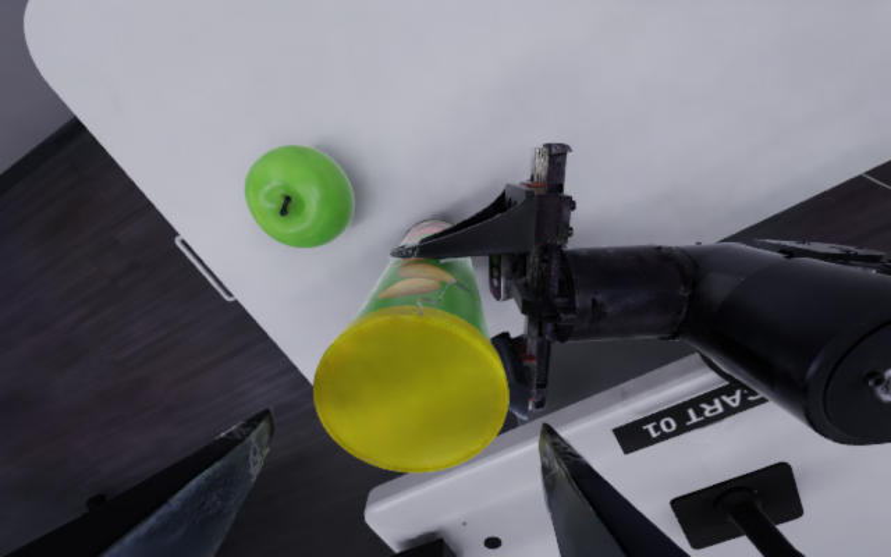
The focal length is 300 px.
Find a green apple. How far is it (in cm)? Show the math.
Position in the image: (297, 187)
Edges: (264, 231), (334, 161)
Span in the image = √((334 − 264)² + (231 − 161)²) = 99 px
Real span ≈ 7.5 cm
Depth = focal length × real span ÷ span in the image = 300 × 7.5 ÷ 99 = 22.7 cm
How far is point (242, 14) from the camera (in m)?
0.240
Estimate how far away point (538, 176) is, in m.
0.159
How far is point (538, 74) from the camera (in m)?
0.252
